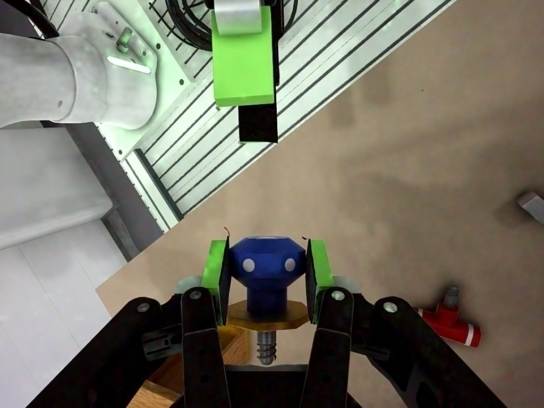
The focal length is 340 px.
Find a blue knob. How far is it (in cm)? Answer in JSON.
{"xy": [278, 263], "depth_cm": 15.2}
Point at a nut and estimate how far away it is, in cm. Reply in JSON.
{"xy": [533, 207], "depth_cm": 27.3}
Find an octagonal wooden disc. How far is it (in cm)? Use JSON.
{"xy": [275, 322], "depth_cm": 15.0}
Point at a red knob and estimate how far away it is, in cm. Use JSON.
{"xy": [446, 323], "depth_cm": 32.9}
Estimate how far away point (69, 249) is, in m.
1.683
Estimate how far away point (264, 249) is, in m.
0.153
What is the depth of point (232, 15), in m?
0.118
